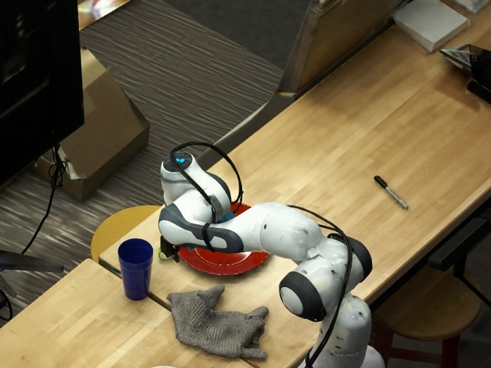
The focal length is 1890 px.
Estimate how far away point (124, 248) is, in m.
4.677
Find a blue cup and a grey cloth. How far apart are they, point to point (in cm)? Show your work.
Blue cup: pixel (142, 253), depth ≈ 469.6 cm
Grey cloth: pixel (198, 305), depth ≈ 462.6 cm
Offset in the image plane ≈ 18.6 cm
Depth offset = 469.6 - 462.6 = 7.0 cm
Total distance = sqrt(offset in the image plane^2 + depth offset^2) = sqrt(18.6^2 + 7.0^2) = 19.9 cm
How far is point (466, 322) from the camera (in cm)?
507.0
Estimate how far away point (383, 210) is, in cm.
492.8
